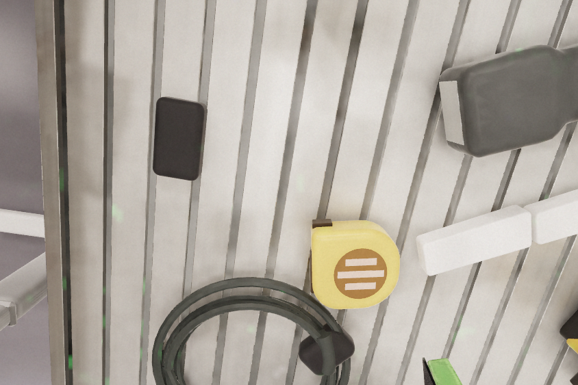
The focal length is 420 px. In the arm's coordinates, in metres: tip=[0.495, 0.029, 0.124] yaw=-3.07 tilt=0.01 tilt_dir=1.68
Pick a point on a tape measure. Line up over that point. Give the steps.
Tape measure: pixel (360, 269)
Spot straight below the gripper: (303, 237)
Offset right in the image ≈ 0.035 m
Offset up in the image ≈ -0.015 m
Image right, in the arm's axes = (cos(yaw), sin(yaw)) = (cos(-3.07), sin(-3.07)) = (-0.997, -0.072)
Image up, in the arm's axes = (-sin(yaw), cos(yaw)) = (0.072, -0.997)
Move = offset right × image right + offset up × image up = 0.035 × (-0.997, -0.072) + (-0.015) × (0.072, -0.997) = (-0.036, 0.012) m
New position = tip + move = (0.495, 0.029) + (-0.036, 0.012) = (0.459, 0.041) m
Length of the move = √((-0.036)² + 0.012²) = 0.038 m
Lined up before the move (within 0.02 m)? 0.038 ≥ 0.02, so no
